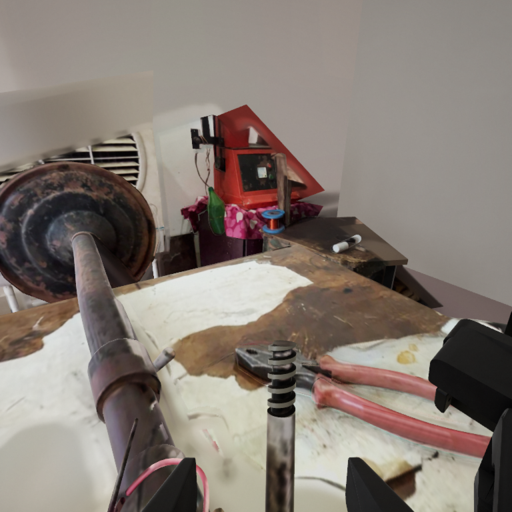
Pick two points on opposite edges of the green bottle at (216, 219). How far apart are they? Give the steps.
Physical span ≈ 26.8 cm
Opposite edges: (216, 193), (216, 235)
Apparent span = 235 − 193 = 42 px
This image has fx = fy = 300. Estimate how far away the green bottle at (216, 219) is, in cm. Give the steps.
Distance from the camera = focal length × physical span / apparent span = 300 × 26.8 / 42 = 191.4 cm
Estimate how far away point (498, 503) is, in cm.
9.0
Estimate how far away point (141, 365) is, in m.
0.241
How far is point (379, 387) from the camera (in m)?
0.297
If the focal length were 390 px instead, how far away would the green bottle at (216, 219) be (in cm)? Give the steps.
Distance from the camera = focal length × physical span / apparent span = 390 × 26.8 / 42 = 248.9 cm
